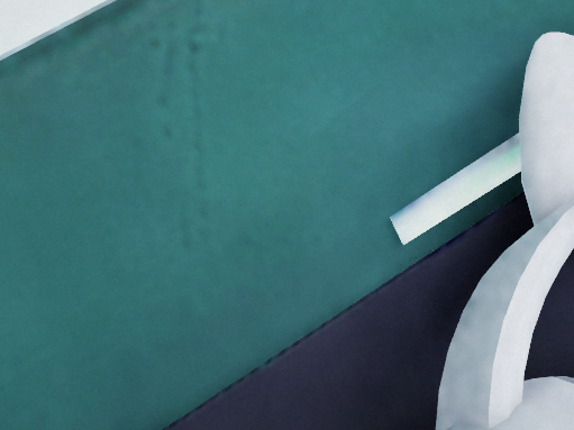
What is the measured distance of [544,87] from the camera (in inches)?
8.54

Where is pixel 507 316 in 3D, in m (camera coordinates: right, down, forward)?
(0.044, 0.020, 0.183)

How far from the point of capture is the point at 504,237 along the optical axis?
240 mm

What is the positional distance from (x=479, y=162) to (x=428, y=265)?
0.031 meters

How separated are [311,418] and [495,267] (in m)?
0.058

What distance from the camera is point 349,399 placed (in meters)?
0.224

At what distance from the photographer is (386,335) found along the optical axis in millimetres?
229

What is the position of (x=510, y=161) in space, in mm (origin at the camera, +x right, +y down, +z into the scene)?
(59, -14, 244)

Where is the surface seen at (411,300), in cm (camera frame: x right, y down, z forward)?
(3.1, 2.2, 23.2)

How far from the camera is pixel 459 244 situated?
0.779ft

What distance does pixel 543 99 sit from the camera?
0.215 metres

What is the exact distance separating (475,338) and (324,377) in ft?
0.156

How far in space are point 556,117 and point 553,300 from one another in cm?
5.2

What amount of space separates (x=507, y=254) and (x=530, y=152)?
2.5cm

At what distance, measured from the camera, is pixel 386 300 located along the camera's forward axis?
0.231 m

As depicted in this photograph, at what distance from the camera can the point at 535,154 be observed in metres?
0.211

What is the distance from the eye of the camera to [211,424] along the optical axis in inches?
8.54

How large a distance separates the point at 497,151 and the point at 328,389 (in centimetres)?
7.7
